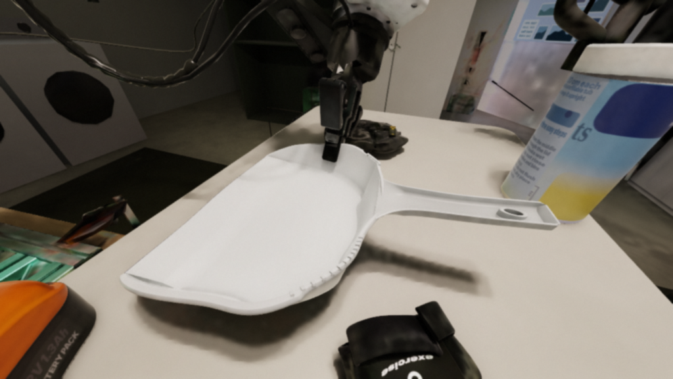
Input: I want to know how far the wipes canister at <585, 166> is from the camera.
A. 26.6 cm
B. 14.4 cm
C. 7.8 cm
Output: A
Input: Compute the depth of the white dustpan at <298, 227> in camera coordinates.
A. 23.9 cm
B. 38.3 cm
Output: A
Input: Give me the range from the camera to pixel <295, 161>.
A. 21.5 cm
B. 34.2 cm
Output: B
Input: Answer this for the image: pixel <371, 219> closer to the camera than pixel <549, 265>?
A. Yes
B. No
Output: A
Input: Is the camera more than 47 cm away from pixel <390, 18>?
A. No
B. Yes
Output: A
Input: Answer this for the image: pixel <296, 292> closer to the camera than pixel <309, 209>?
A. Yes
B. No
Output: A
